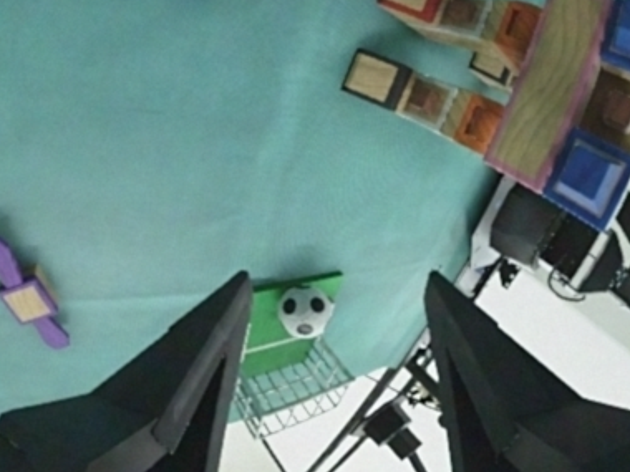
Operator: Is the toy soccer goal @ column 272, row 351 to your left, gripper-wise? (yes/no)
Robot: Yes
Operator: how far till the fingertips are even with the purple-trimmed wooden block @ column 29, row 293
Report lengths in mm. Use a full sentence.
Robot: Ignoring sideways offset, the purple-trimmed wooden block @ column 29, row 293 is ahead of the fingertips along the gripper's pointing direction by 15 millimeters.
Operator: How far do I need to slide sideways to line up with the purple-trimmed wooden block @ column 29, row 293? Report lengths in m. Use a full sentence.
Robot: Laterally, the purple-trimmed wooden block @ column 29, row 293 lies away from the gripper tips by 0.177 meters left.
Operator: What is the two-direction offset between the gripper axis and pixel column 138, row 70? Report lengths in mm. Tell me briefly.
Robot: It's 98 millimeters left and 70 millimeters up.
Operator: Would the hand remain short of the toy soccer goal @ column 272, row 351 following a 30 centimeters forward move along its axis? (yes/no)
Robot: No
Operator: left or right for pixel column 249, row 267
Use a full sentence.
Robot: To bring the tool in line with pixel column 249, row 267, nudge it left.
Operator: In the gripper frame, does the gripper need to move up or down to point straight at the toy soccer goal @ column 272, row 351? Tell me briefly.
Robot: Shift down.
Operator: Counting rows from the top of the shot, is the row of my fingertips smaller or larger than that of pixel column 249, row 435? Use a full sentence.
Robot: The row number is smaller for the fingertips.
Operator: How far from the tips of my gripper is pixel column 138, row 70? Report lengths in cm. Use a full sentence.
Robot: Measured at the fingertips, my distance to pixel column 138, row 70 is 14.1 centimeters.
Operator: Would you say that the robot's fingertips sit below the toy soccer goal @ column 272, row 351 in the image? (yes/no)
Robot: No.
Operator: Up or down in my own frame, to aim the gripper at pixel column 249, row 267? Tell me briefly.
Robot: Go down.
